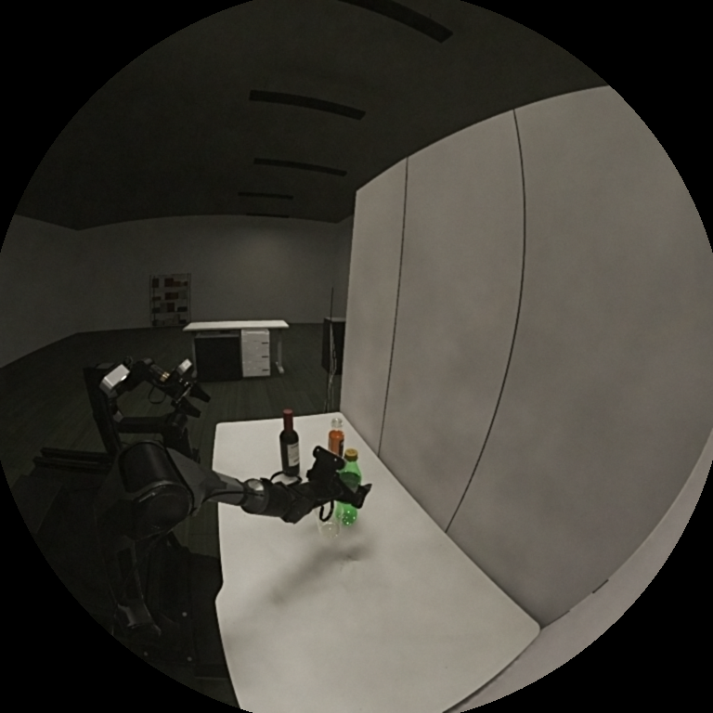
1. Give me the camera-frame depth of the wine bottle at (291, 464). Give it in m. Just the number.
0.739
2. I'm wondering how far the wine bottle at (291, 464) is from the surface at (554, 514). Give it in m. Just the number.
0.718
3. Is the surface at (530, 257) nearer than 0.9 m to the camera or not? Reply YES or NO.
YES
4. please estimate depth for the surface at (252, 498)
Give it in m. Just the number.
0.303
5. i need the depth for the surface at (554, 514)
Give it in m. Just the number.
0.302
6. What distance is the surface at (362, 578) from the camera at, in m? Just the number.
0.426
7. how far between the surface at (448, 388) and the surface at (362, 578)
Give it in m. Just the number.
0.500
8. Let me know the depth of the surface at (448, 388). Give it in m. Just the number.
0.582
